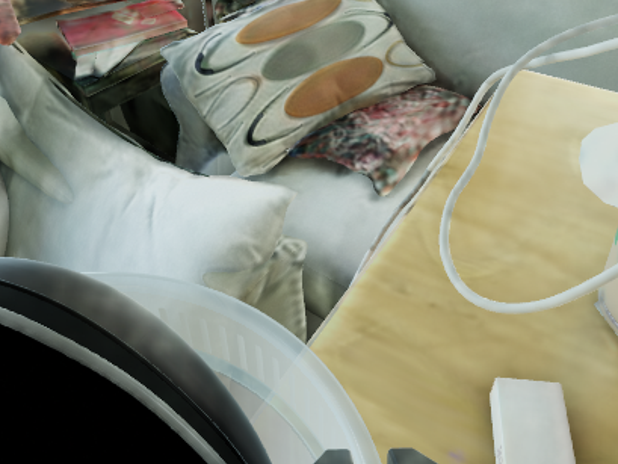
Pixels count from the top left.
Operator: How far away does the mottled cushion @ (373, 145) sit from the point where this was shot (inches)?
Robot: Somewhere near 48.0 inches.
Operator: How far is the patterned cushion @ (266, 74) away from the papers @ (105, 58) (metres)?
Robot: Somewhere around 0.349 metres.
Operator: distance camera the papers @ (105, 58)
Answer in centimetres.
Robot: Somewhere near 132.0 centimetres.
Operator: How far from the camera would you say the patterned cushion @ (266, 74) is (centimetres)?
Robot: It's about 121.9 centimetres away.
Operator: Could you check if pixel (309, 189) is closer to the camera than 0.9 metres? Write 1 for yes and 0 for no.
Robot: 0
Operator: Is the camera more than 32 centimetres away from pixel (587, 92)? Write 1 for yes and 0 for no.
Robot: 1
